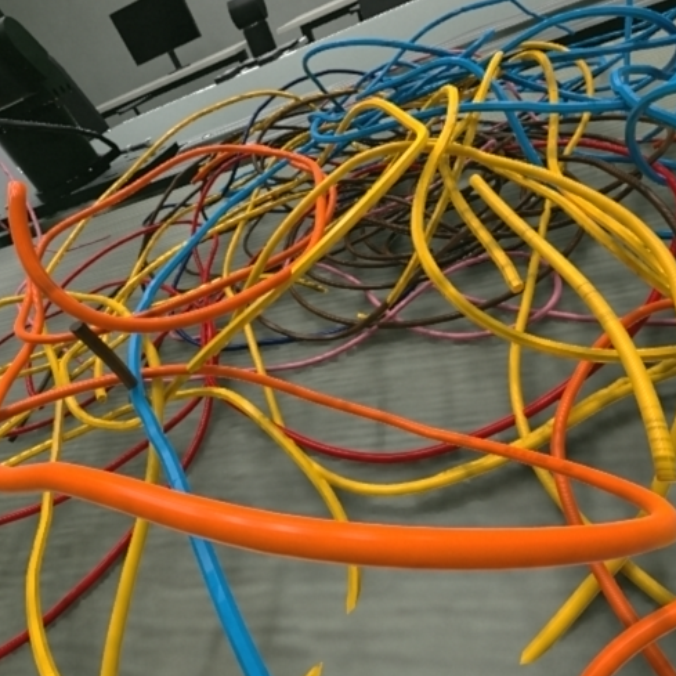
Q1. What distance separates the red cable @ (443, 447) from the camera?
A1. 77 millimetres

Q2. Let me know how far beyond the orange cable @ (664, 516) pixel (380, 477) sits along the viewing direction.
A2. 53 millimetres

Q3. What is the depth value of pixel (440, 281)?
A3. 62 millimetres

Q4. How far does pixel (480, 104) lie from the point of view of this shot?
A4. 90 millimetres

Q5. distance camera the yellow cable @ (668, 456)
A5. 42 millimetres

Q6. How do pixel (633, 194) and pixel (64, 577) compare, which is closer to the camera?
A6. Pixel (64, 577)

